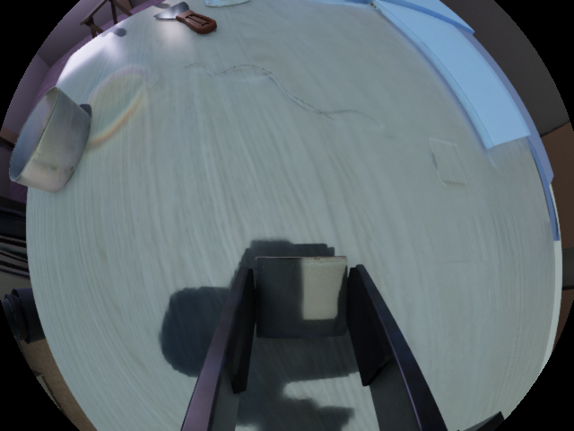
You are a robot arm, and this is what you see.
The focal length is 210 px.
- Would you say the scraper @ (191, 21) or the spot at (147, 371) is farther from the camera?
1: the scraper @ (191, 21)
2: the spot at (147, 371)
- 1
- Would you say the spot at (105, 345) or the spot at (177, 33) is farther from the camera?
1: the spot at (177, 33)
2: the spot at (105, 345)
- 1
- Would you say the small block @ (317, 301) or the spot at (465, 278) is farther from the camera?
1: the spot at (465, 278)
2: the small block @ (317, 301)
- 1
